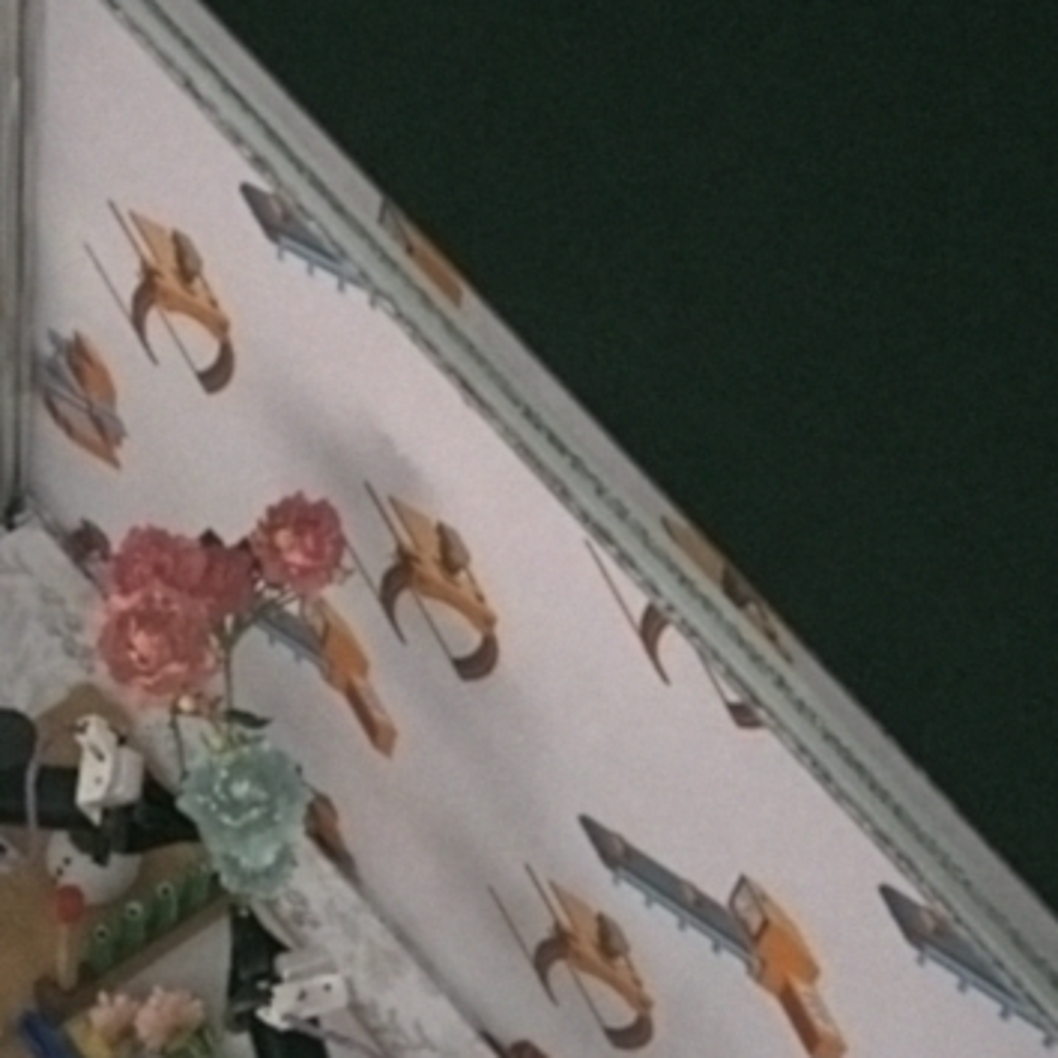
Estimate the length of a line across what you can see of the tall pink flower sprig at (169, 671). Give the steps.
Actual size ~ 8.2 cm
Opposite edges: (125, 698), (219, 642)
Apparent size = sqrt((219 - 125)**2 + (698 - 642)**2) = 109 px
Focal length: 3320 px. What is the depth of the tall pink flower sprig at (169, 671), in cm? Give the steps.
Distance from the camera = focal length * actual size / apparent size = 3320 * 8.2 / 109 = 249.8 cm
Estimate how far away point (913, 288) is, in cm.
444.2
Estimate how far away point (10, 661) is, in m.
3.171
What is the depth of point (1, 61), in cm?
266.9
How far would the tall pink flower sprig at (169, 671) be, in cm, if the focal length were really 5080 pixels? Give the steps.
Distance from the camera = focal length * actual size / apparent size = 5080 * 8.2 / 109 = 382.2 cm
